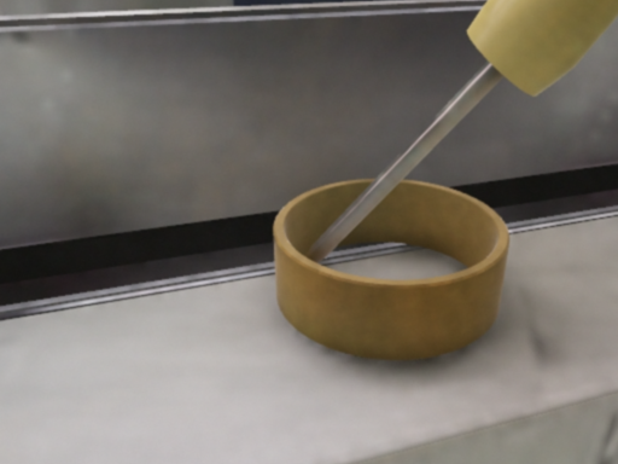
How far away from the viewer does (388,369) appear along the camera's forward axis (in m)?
0.162

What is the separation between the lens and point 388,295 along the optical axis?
154mm

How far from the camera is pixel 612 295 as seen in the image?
7.51 inches

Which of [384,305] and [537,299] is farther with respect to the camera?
[537,299]

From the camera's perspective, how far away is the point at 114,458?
13.7 centimetres

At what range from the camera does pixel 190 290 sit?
0.647 ft

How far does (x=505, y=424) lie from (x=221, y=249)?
134 mm

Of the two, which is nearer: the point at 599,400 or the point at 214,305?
the point at 599,400

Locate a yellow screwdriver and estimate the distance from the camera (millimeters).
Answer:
(513, 50), 123 millimeters

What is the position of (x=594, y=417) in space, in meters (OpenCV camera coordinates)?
(0.072, 0.047, 0.155)

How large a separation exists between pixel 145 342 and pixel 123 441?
0.036m

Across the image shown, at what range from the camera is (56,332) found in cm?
17.9

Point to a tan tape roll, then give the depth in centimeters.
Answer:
[355,326], 16.0 centimeters

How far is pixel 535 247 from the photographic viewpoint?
219 millimetres

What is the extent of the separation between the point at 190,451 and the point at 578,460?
0.100m

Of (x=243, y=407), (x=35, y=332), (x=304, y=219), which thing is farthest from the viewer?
(x=304, y=219)

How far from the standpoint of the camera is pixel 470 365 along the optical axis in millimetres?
163

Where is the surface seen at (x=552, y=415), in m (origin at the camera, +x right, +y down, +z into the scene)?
(0.059, 0.044, 0.149)

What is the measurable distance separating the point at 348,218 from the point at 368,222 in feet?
0.186
